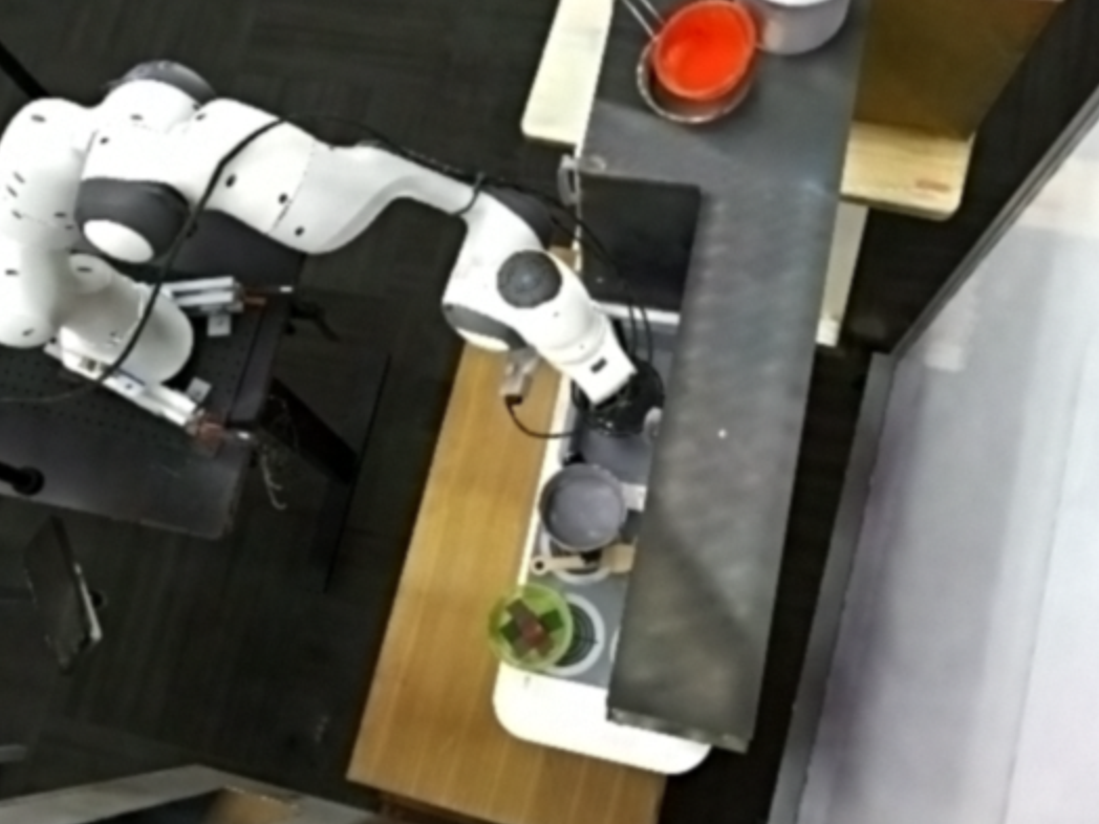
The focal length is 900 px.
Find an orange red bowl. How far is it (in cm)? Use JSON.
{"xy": [693, 57], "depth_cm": 103.5}
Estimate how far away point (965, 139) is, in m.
1.538
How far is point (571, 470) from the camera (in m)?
1.290
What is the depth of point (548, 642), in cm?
125.5
